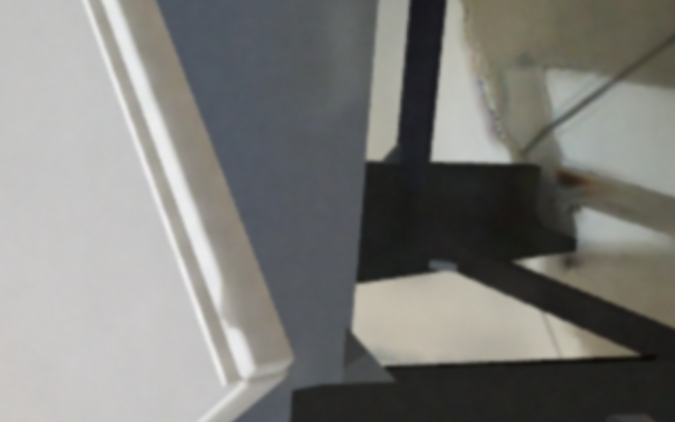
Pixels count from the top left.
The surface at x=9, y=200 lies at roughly 24.0 cm from the camera.
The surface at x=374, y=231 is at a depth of 67.3 cm.
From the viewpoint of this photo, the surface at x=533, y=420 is 33.3 cm away.
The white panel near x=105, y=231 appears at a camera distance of 19.9 cm.
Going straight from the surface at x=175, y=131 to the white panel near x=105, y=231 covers 3.2 cm.
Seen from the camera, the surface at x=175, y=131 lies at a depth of 17.8 cm.
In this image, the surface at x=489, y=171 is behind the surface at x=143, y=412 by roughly 54.4 cm.
